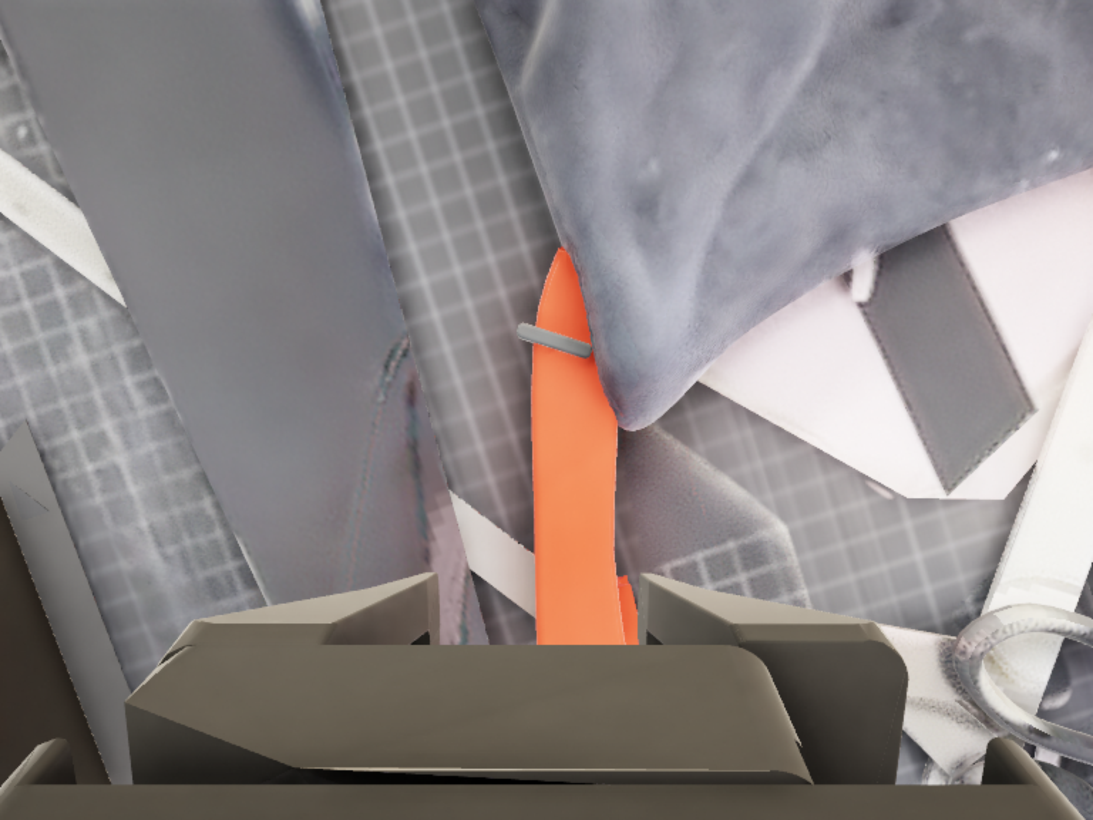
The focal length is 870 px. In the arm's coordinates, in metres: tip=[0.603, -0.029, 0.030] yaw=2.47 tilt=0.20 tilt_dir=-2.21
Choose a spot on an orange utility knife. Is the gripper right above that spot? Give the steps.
Orange utility knife: at (567, 474)
Spot straight below the gripper: (541, 550)
Offset right in the picture: about 0.006 m
Offset up in the picture: about 0.019 m
Picture right, in the arm's axes = (cos(yaw), sin(yaw)) = (cos(2.47), sin(2.47)) = (-0.783, 0.622)
Picture up, in the arm's axes = (-sin(yaw), cos(yaw)) = (-0.622, -0.783)
Move = offset right * picture right + offset up * picture up = 0.006 * (-0.783, 0.622) + 0.019 * (-0.622, -0.783) = (-0.017, -0.011) m
New position = tip + move = (0.603, -0.029) + (-0.017, -0.011) = (0.586, -0.040) m
Distance to move = sqrt((-0.017)^2 + (-0.011)^2) = 0.02025 m
Lined up (within 0.02 m)? 0.02025 >= 0.02, so no
